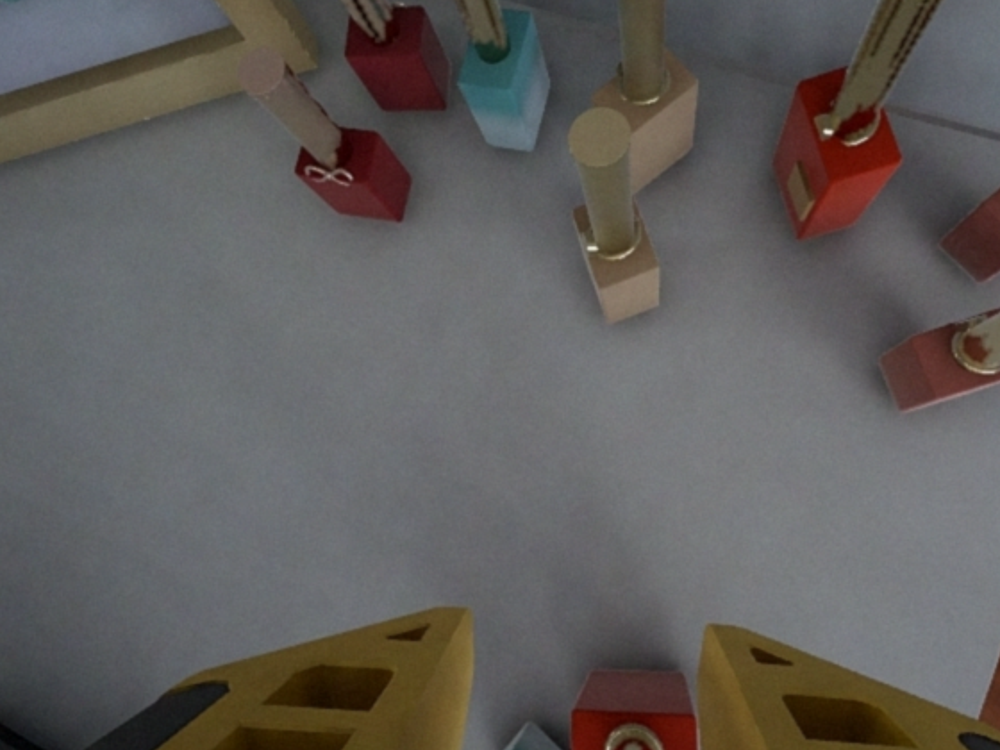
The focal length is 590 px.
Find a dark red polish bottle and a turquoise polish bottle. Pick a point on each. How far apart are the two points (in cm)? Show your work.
Dark red polish bottle: at (391, 77), depth ≈ 23.3 cm
Turquoise polish bottle: at (522, 84), depth ≈ 21.4 cm
Difference across the image ≈ 5.5 cm
Depth difference = 23.3 - 21.4 = 1.9 cm
Total distance = √(difference across the image² + depth difference²) = √(5.5² + 1.9²) = 5.8 cm
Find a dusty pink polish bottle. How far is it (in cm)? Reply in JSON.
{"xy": [927, 383], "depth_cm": 17.6}
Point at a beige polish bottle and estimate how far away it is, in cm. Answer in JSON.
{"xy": [627, 288], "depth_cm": 19.7}
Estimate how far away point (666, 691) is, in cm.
18.5
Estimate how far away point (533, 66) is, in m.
0.22
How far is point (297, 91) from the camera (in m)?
0.18
